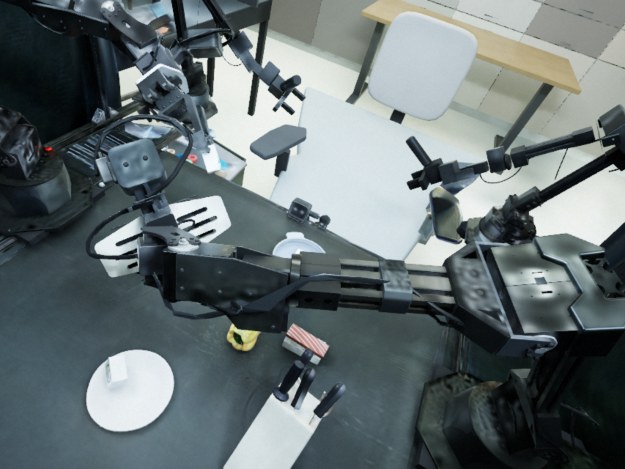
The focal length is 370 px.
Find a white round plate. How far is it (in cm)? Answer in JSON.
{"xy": [119, 403], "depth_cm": 55.0}
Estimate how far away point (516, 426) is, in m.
0.506
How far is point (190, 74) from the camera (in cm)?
103.2
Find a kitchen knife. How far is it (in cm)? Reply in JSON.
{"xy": [308, 376], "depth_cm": 45.9}
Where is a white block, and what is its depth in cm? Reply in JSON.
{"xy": [116, 377], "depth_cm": 53.5}
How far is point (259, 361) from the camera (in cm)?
64.1
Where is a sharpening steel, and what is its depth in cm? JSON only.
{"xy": [291, 379], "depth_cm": 46.4}
